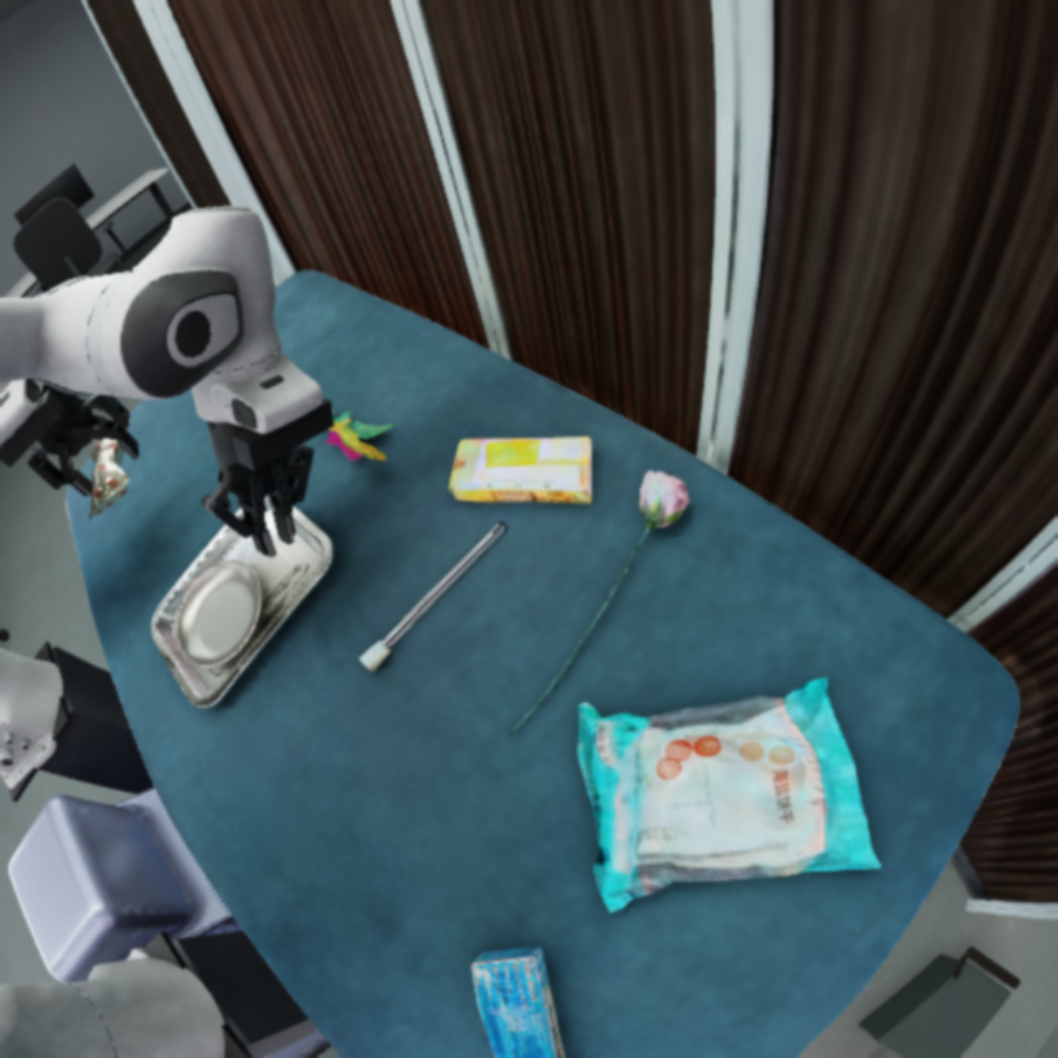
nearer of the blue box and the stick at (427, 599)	the blue box
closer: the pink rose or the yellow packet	the pink rose
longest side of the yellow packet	148 mm
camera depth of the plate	560 mm
